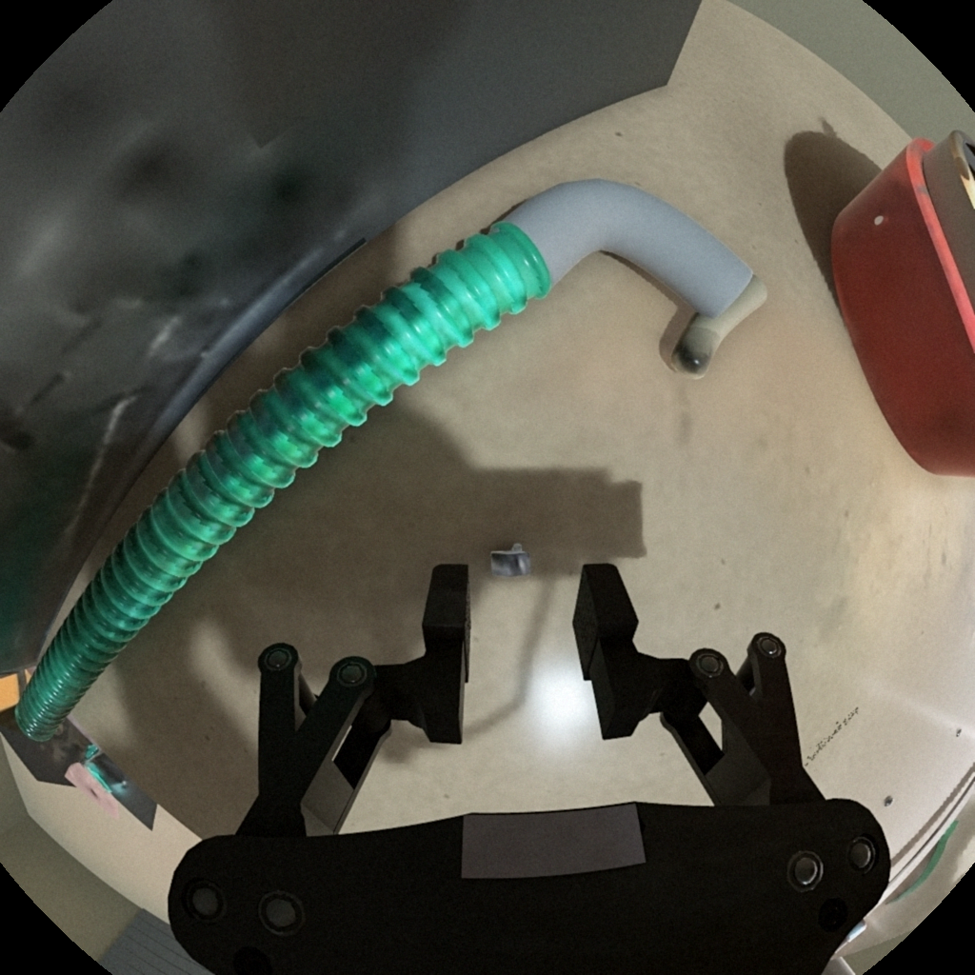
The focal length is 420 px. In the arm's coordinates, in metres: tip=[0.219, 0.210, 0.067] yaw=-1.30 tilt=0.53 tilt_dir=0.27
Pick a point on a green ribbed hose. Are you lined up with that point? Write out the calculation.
Green ribbed hose: at (280, 427)
Spot straight below the gripper: (515, 575)
Error right in the image: about -0.057 m
Error up in the image: about 0.038 m
Image right, in the arm's axes = (cos(yaw), sin(yaw)) = (cos(-1.30), sin(-1.30)) = (0.267, -0.964)
Image up, in the arm's axes = (-sin(yaw), cos(yaw)) = (0.964, 0.267)
Move = error right * image right + error up * image up = -0.057 * (0.267, -0.964) + 0.038 * (0.964, 0.267) = (0.021, 0.065) m
New position = tip + move = (0.219, 0.210) + (0.021, 0.065) = (0.240, 0.275) m
Length of the move = sqrt(0.021^2 + 0.065^2) = 0.068 m
Lined up (within 0.02 m)? 0.068 >= 0.02, so no
